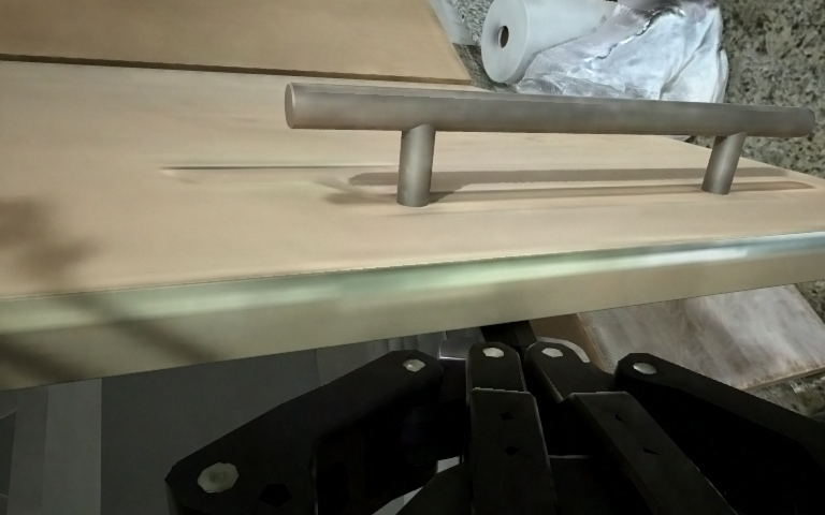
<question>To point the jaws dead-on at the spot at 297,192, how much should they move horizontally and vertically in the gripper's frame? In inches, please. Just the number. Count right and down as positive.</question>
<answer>[-2.3, -1.5]</answer>
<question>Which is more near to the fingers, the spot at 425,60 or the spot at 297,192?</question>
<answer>spot at 297,192</answer>
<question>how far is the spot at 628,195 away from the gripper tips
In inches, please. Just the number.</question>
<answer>2.9</answer>
